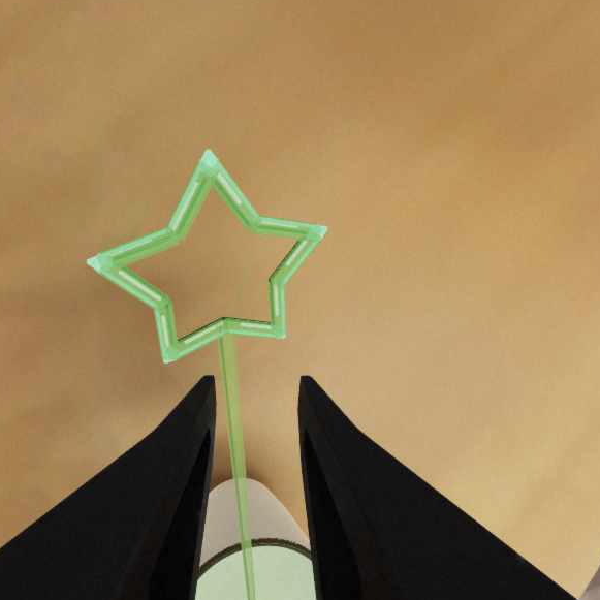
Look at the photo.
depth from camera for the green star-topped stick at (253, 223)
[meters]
0.071 meters
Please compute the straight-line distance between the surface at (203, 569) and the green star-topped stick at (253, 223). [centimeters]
15.7 centimeters
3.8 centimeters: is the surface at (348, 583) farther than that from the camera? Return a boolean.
true
